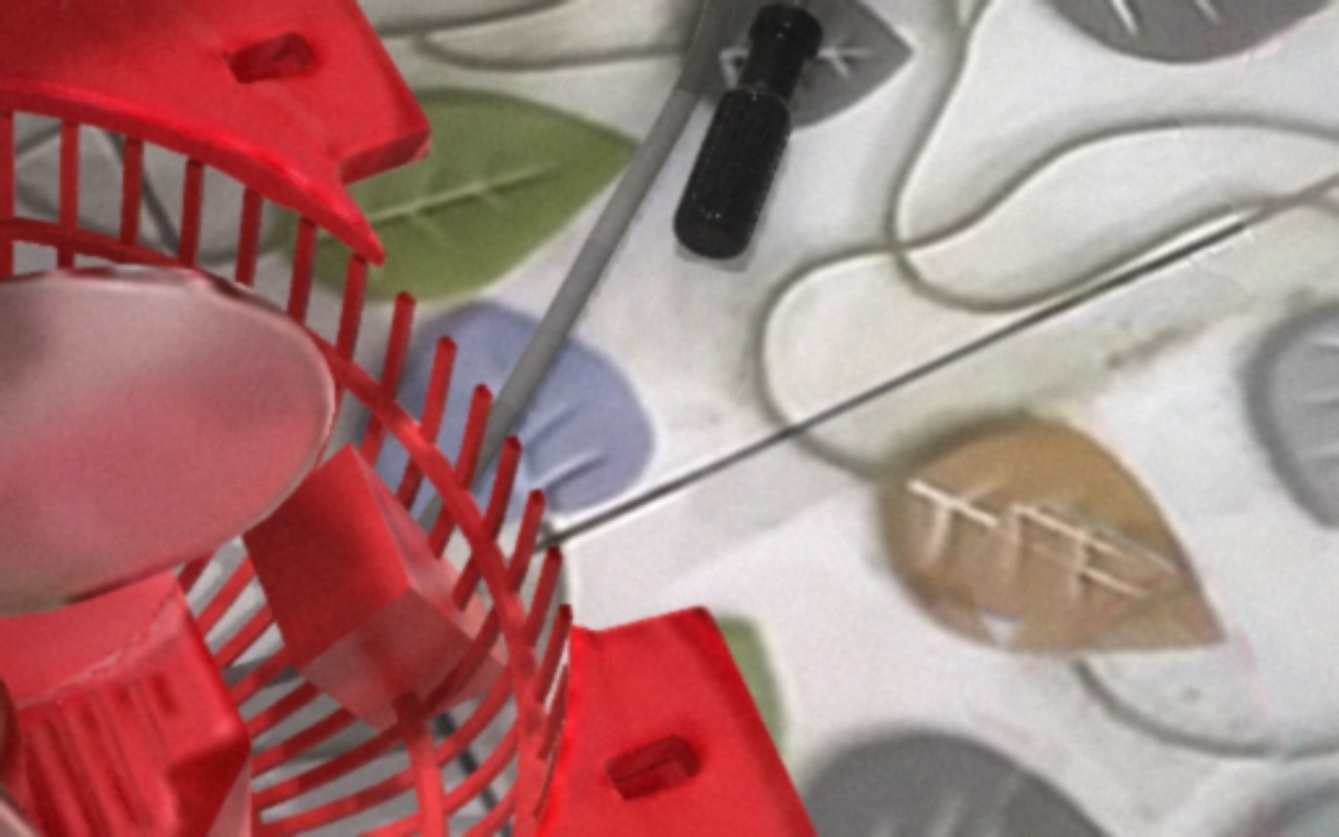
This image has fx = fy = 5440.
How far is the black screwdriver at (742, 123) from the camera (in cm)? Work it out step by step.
Physical span ~ 1.4 cm
Edges: (714, 112), (786, 140)
Span in pixels = sqrt((786 - 714)**2 + (140 - 112)**2) = 77 px
Distance = focal length * physical span / span in pixels = 5440 * 1.4 / 77 = 98.9 cm
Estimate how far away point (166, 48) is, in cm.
86.9
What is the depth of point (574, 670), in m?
0.810
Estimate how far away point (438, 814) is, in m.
0.869
